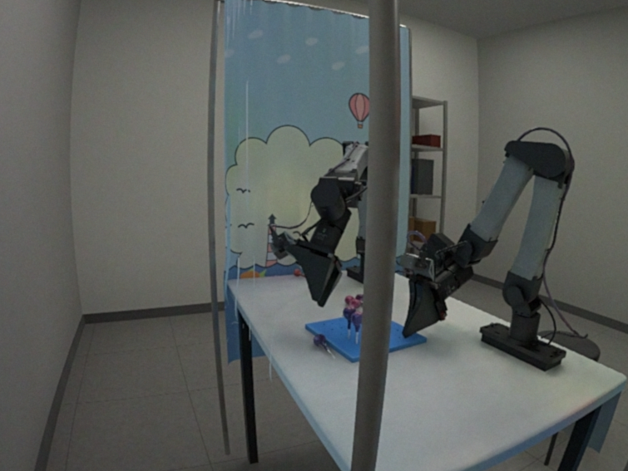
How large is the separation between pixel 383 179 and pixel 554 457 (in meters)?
1.698

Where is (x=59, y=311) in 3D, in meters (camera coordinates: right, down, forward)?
(-1.464, 0.413, 1.928)

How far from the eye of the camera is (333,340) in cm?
78.9

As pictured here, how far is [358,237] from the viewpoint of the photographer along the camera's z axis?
1219mm

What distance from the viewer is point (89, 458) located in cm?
124.3

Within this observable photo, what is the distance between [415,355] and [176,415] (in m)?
1.371

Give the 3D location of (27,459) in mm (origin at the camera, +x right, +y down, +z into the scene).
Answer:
(-1020, 773, 981)

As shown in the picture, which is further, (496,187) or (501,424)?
(496,187)

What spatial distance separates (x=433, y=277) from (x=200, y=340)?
2099 mm

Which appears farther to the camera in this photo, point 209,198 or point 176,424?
point 176,424

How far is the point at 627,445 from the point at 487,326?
1.352 metres

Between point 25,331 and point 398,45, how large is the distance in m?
1.690

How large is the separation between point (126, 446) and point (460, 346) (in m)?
1.405

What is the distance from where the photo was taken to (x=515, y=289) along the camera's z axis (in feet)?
2.272

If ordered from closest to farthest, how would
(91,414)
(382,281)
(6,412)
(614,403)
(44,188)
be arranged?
1. (382,281)
2. (614,403)
3. (6,412)
4. (91,414)
5. (44,188)

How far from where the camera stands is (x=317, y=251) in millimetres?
778

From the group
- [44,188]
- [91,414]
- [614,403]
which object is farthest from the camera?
[44,188]

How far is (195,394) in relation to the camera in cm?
184.7

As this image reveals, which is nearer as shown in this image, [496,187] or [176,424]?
[496,187]

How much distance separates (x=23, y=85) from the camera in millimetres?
1314

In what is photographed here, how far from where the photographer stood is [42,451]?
1137 millimetres

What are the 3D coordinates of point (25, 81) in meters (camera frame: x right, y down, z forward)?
(-1.252, -0.696, 1.330)

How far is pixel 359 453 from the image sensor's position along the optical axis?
0.293m
